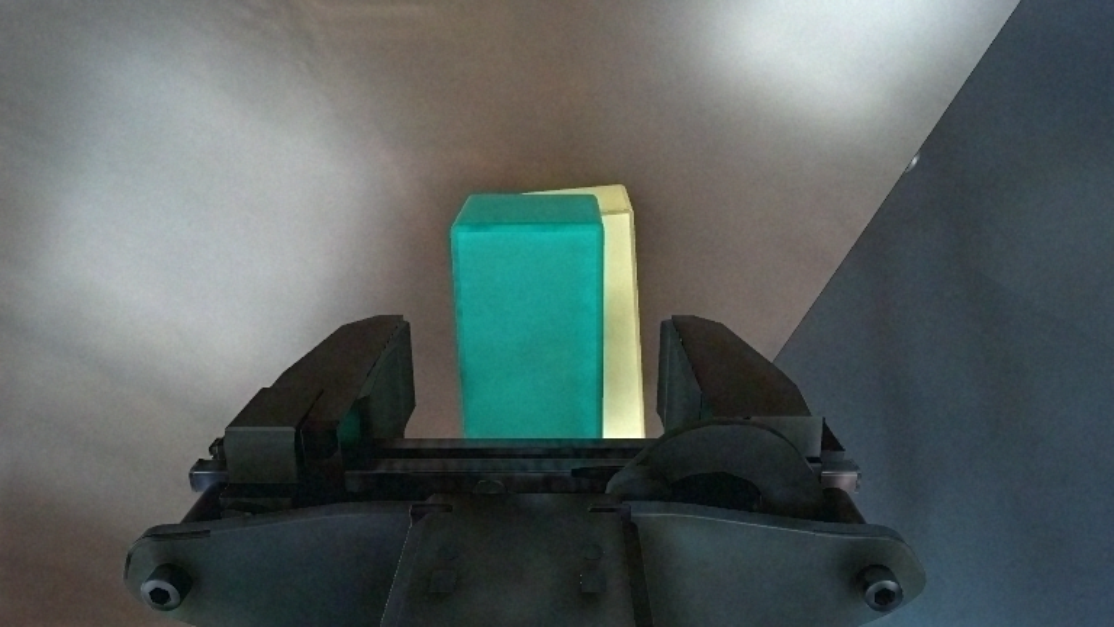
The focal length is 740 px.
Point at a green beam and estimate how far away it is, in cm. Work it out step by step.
Location: (512, 264)
Opposite edges: (457, 316), (603, 316)
Size in pixels = 603 − 457 = 146 px
Physical size ≈ 2.9 cm
Distance = focal length × physical size / size in pixels = 740 × 2.9 / 146 = 14.7 cm
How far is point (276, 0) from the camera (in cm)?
17.9
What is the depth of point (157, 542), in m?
0.093
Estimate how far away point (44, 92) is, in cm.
18.7
